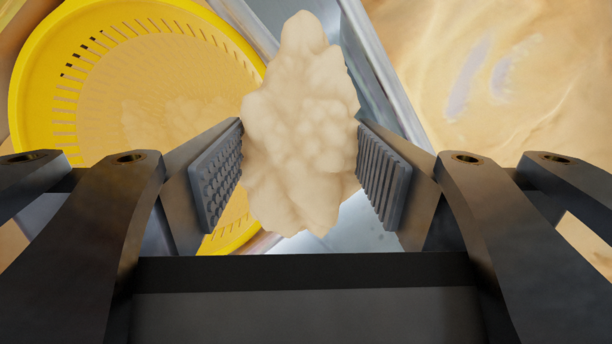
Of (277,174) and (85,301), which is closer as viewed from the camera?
(85,301)

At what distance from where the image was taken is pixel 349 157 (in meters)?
0.094

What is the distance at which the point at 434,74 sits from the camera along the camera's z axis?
0.915 feet

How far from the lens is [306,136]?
0.282 feet

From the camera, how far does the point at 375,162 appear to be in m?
0.073

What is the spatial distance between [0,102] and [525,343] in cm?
33.4

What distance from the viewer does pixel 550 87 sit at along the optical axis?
9.82 inches

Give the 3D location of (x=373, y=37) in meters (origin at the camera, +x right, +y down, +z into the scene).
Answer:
(0.044, -0.087, 0.140)

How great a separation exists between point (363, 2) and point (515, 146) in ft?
0.857

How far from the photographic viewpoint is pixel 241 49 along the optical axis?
0.535 feet

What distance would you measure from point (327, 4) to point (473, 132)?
0.241 meters

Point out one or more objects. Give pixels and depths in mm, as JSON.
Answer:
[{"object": "yellow plastic strainer", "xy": [48, 34], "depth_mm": 163}]

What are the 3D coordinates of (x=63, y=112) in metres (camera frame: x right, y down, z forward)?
(-0.224, -0.055, 0.199)

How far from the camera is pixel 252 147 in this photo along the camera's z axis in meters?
0.091

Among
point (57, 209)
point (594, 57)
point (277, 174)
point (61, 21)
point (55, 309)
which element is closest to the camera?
point (55, 309)

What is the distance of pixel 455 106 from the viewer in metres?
0.287

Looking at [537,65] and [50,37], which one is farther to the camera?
[537,65]

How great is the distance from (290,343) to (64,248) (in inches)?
0.98
